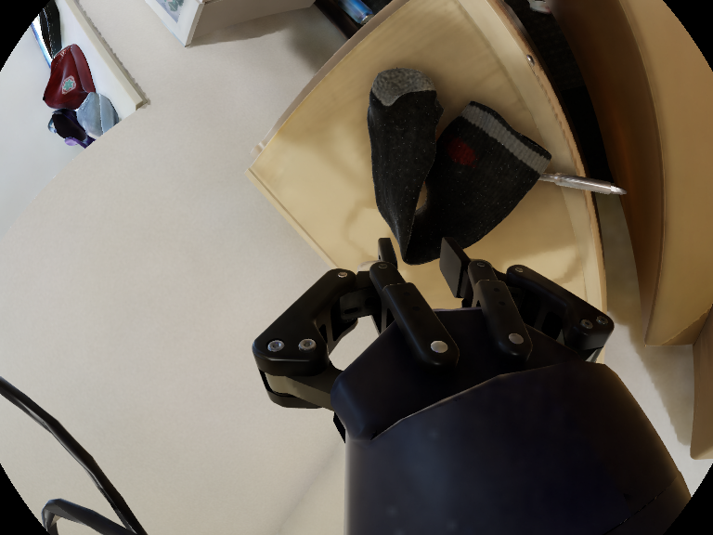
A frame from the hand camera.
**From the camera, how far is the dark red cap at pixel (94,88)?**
From the look of it, the dark red cap at pixel (94,88) is 13.8 inches from the camera.

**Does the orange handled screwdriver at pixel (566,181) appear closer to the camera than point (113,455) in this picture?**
Yes.

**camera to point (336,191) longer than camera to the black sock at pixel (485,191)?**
Yes.

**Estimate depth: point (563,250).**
The camera sees point (563,250) at a depth of 8.6 inches.

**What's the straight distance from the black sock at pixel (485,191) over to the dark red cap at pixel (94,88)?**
From the black sock at pixel (485,191) to the dark red cap at pixel (94,88) it is 32.2 inches.

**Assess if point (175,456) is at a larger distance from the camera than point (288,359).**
Yes.

